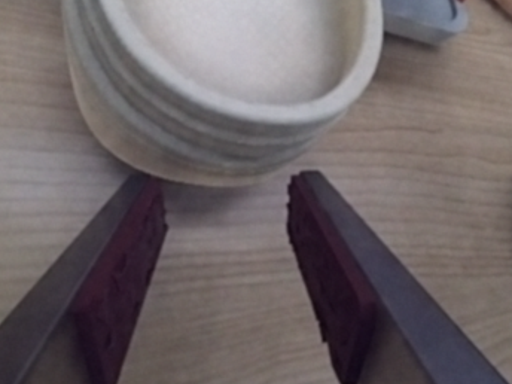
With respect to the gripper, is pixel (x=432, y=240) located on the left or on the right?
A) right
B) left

A)

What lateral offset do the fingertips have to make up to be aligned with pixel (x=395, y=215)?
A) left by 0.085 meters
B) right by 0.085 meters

B)

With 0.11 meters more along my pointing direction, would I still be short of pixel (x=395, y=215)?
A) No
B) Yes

A)

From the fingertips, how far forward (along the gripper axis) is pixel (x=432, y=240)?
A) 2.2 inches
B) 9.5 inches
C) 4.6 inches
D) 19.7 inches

A)

